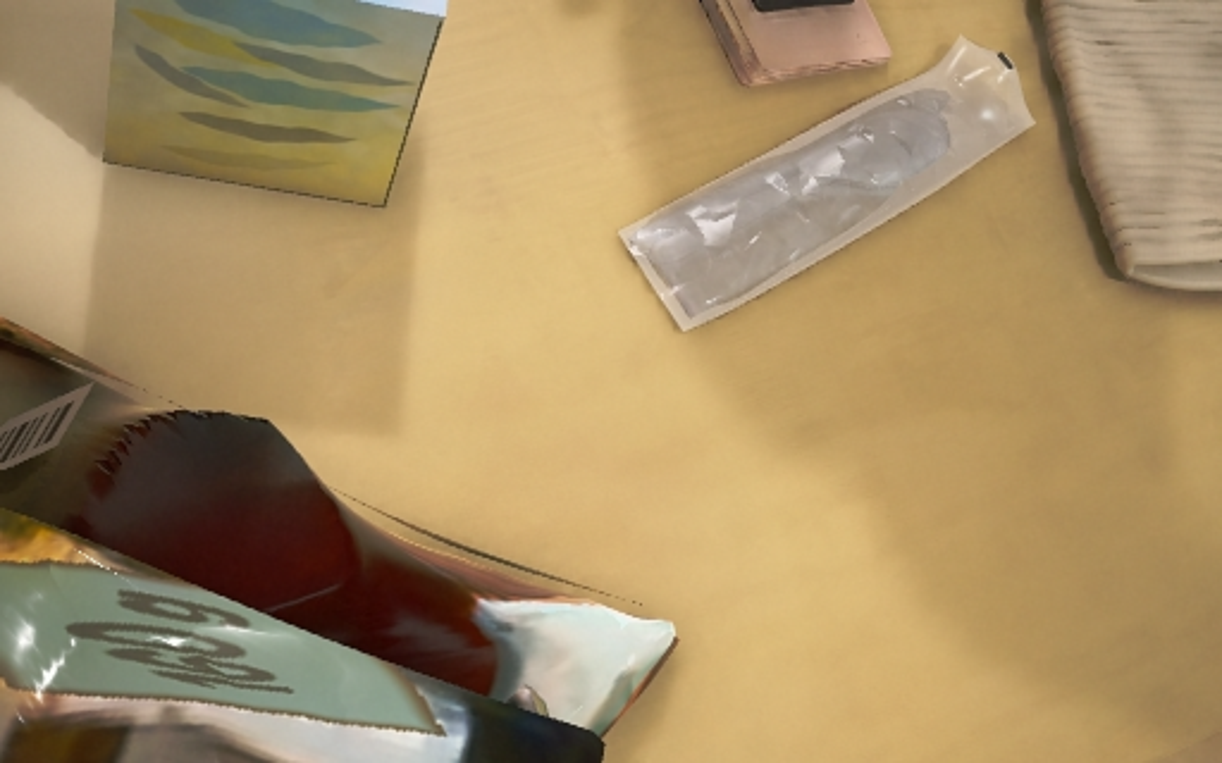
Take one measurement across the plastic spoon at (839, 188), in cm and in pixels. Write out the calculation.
Physical size ≈ 5.0 cm
Edge pixels: (806, 131), (865, 233)
Size in the image = √((865 - 806)² + (233 - 131)²) = 118 px
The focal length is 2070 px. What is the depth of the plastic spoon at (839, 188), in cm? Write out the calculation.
Depth = focal length · physical size / size in the image = 2070 · 5.0 / 118 = 87.7 cm
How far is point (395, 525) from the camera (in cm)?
75.2
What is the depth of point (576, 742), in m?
0.628
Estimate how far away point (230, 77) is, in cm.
73.3
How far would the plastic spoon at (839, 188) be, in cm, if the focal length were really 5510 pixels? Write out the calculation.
Depth = focal length · physical size / size in the image = 5510 · 5.0 / 118 = 233.5 cm
